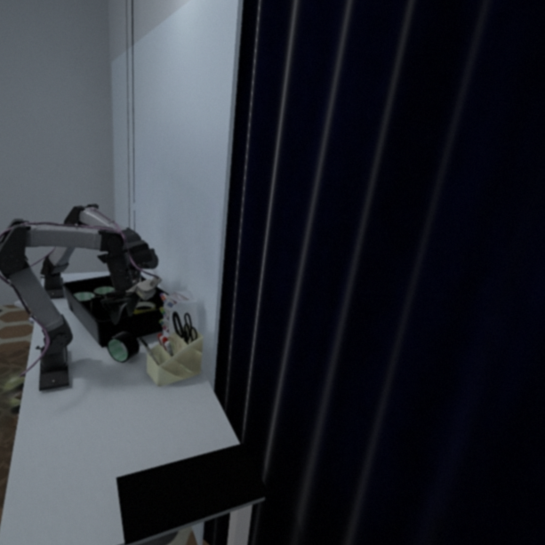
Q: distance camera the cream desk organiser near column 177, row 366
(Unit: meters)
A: 1.152
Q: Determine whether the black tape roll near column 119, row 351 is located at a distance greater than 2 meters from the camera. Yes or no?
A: No.
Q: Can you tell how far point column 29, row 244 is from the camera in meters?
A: 0.978
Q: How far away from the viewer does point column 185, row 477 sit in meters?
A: 0.853
